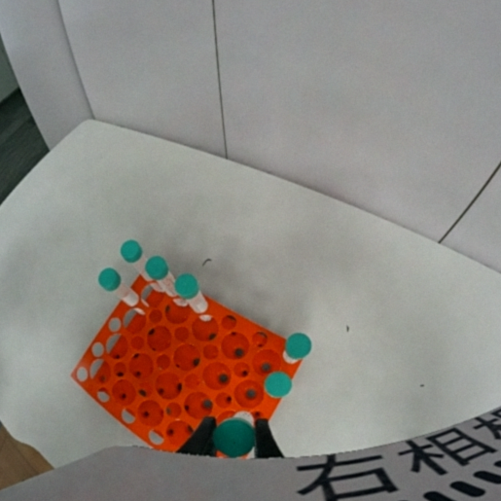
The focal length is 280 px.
From the fingertips, the distance to the orange test tube rack at column 194, row 378 comes to 189 millimeters.
